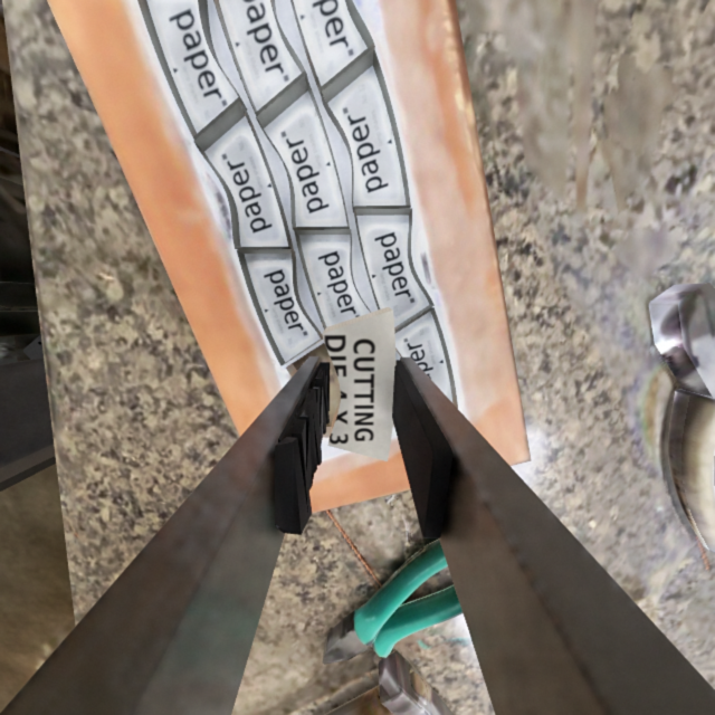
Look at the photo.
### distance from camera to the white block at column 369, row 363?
Maybe 0.075m.

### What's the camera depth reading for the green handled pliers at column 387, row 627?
Its depth is about 0.165m.

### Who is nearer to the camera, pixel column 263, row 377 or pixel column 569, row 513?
It's pixel column 263, row 377.

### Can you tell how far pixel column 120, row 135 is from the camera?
0.103m from the camera.

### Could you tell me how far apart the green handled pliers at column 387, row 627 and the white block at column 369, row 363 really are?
Close to 0.210m.

